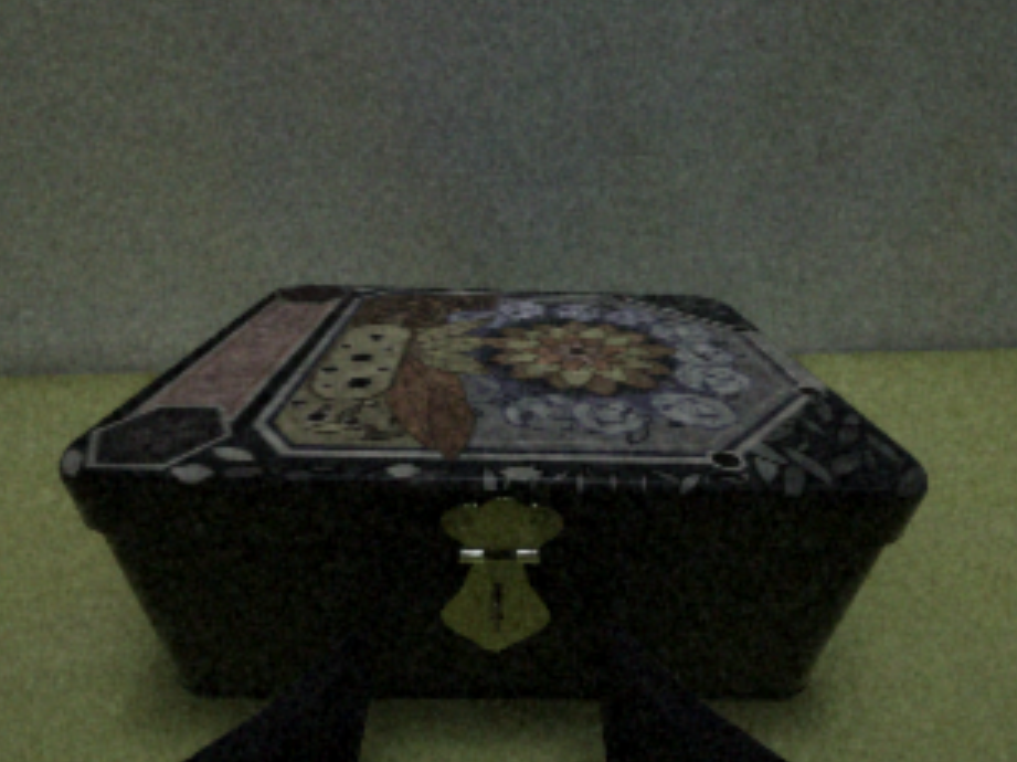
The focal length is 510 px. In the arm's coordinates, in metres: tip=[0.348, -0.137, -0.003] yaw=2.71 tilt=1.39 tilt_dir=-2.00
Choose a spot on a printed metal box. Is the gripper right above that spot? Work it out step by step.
Printed metal box: at (697, 452)
Spot straight below the gripper: (484, 720)
Error right in the image ≈ 0.042 m
Error up in the image ≈ 0.016 m
Image right, in the arm's axes = (cos(yaw), sin(yaw)) = (cos(2.71), sin(2.71)) = (-0.908, 0.418)
Image up, in the arm's axes = (-sin(yaw), cos(yaw)) = (-0.418, -0.908)
Move = error right × image right + error up × image up = 0.042 × (-0.908, 0.418) + 0.016 × (-0.418, -0.908) = (-0.045, 0.003) m
Goal = tip + move = (0.348, -0.137) + (-0.045, 0.003) = (0.303, -0.134) m
Length of the move = √((-0.045)² + 0.003²) = 0.045 m
Lined up (within 0.02 m)? 0.045 ≥ 0.02, so no
